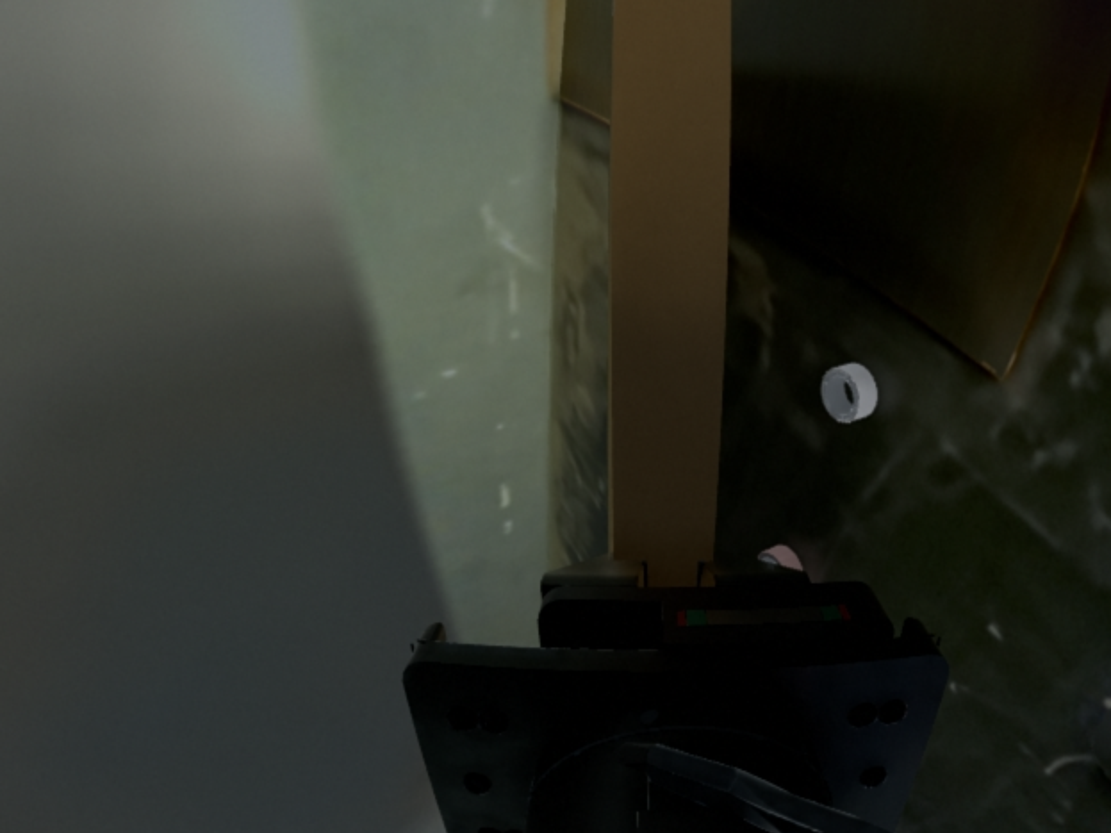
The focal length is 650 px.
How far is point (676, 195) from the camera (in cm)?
11.9
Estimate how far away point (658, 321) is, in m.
0.129
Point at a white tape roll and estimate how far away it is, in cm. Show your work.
Pixel: (849, 371)
Opposite edges: (842, 365), (855, 418)
Size in pixels = √((855 - 842)² + (418 - 365)²) = 55 px
True size ≈ 3.6 cm
Depth = focal length · true size / size in pixels = 650 · 3.6 / 55 = 42.5 cm
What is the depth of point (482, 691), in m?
0.105
